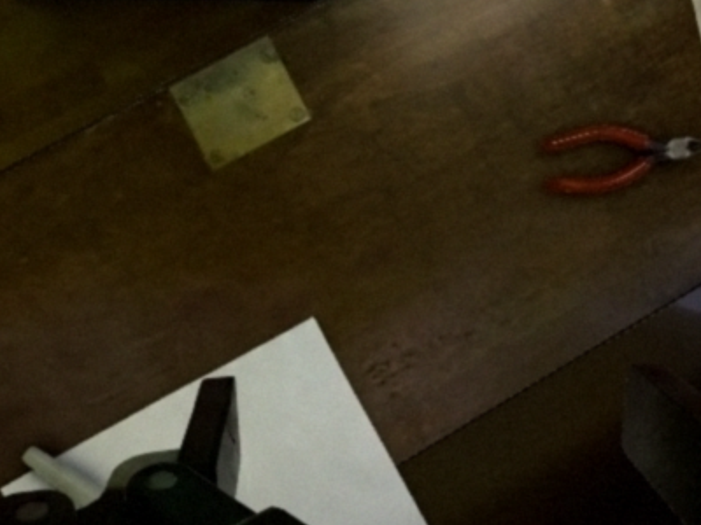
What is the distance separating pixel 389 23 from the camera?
1.697 ft

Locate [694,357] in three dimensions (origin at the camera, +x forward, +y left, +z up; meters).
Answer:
(0.598, -0.278, -0.077)

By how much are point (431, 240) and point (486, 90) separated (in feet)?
0.393

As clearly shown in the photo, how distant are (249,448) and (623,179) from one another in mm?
349

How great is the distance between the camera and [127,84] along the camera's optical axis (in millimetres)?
1224

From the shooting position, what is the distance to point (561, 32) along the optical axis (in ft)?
1.785

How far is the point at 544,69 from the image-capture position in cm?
54.4

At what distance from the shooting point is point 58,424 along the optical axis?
1.641ft

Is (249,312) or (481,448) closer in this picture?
(249,312)

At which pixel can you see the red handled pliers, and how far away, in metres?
[635, 170], 0.557 metres

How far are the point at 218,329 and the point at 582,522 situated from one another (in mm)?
338

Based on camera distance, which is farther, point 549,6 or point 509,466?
point 509,466

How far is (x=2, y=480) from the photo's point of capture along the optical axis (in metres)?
0.496

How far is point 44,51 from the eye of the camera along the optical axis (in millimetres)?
1186

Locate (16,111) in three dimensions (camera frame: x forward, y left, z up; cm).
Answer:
(118.9, 57.7, 26.2)

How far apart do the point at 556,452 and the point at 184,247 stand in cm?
33.5

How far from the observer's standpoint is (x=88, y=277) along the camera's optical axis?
1.619ft
